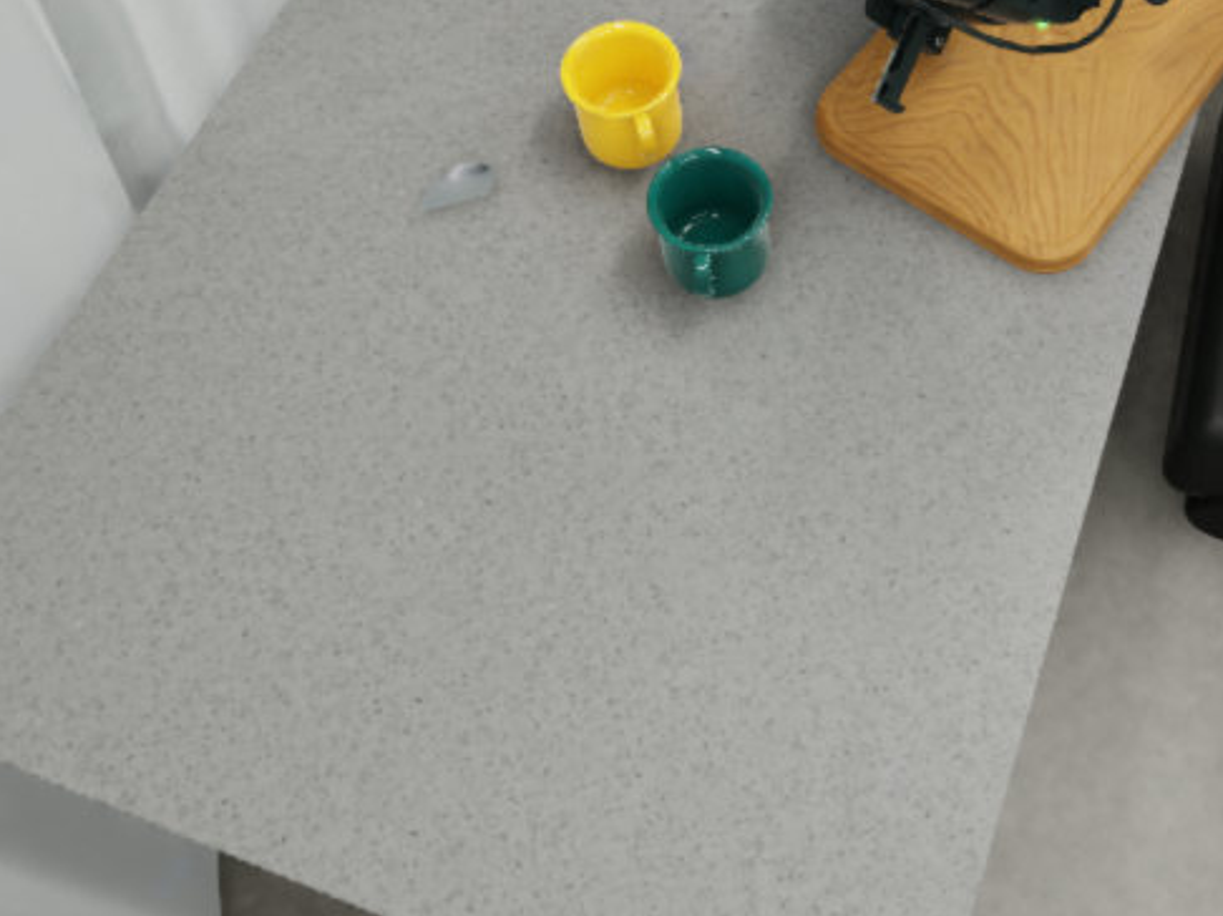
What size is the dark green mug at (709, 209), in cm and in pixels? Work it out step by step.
Actual span ≈ 9.9 cm
Edge pixels: (709, 146), (709, 298)
Apparent span = 298 - 146 = 152 px
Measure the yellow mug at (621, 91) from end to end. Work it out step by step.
Actual span ≈ 9.8 cm
Edge pixels: (621, 22), (621, 167)
Apparent span = 167 - 22 = 145 px
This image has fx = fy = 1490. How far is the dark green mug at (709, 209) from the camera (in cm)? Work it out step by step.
Depth = focal length * actual span / apparent span = 1490 * 9.9 / 152 = 97.0 cm
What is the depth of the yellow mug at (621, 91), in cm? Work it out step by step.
Depth = focal length * actual span / apparent span = 1490 * 9.8 / 145 = 100.7 cm
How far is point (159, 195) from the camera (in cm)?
101.8
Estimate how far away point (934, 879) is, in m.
0.797
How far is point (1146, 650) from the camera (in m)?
1.662
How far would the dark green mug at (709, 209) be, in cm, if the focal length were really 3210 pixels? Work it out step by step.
Depth = focal length * actual span / apparent span = 3210 * 9.9 / 152 = 209.1 cm
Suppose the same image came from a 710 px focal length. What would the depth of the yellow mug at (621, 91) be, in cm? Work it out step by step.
Depth = focal length * actual span / apparent span = 710 * 9.8 / 145 = 48.0 cm
